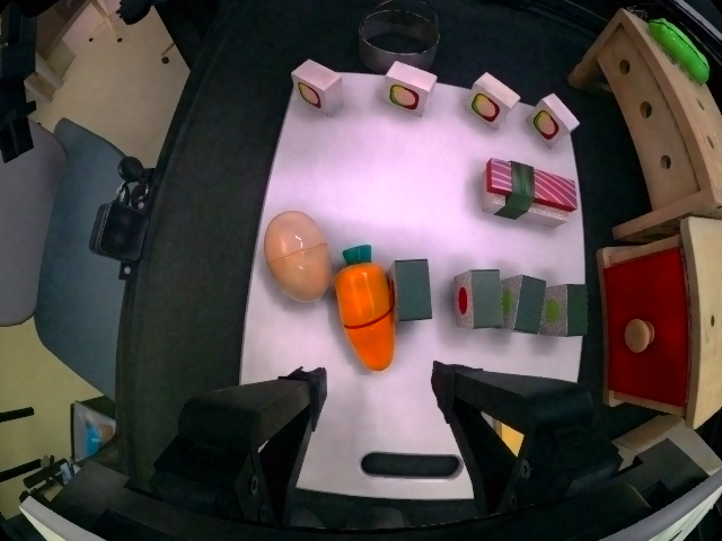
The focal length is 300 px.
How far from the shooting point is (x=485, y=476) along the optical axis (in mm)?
76

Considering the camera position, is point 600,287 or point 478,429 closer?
point 478,429

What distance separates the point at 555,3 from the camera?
10.33 inches

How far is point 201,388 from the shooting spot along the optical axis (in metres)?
0.212

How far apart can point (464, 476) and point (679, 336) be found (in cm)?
19.4

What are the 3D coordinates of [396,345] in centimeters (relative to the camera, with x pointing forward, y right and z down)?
(20.9, 2.5, 5.3)

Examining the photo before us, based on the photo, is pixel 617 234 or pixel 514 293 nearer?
pixel 514 293

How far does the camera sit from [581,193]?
9.24 inches

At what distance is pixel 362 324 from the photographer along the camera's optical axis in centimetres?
17.9

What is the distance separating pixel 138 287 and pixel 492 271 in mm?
285

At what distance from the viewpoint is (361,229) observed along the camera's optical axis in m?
0.221

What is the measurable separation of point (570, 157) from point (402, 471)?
0.318 m

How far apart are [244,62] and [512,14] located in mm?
356

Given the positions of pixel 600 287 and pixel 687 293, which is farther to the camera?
pixel 600 287

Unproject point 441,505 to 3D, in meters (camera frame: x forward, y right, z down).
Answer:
(0.196, 0.068, 0.197)

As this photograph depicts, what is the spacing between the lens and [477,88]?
0.205m

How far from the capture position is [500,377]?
0.290ft
